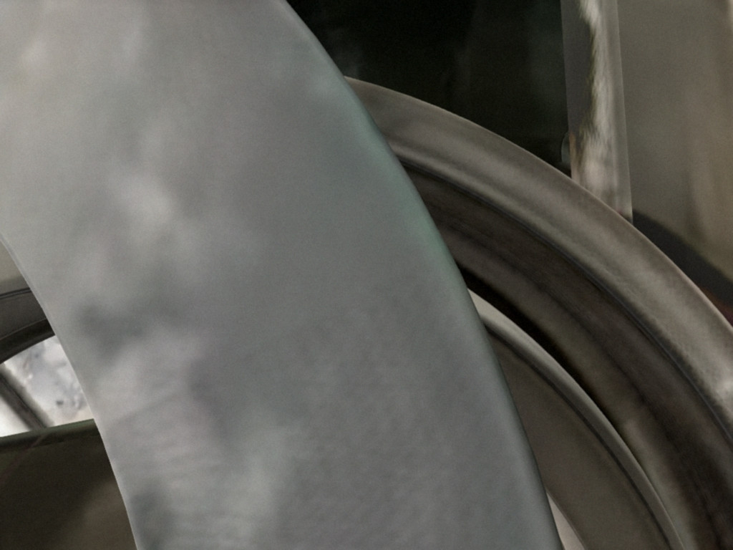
**If I drew a straight line from the surface at [217, 504] to the surface at [69, 399], how long would it be? [cm]**
Approximately 101.4cm.

**If I drew a straight line from the surface at [698, 313] to the surface at [647, 16], how long would it be? [cm]**
Approximately 9.7cm.

**If I drew a straight line from the surface at [31, 349] to the surface at [634, 397], how long would it be? [cm]**
Approximately 100.9cm.

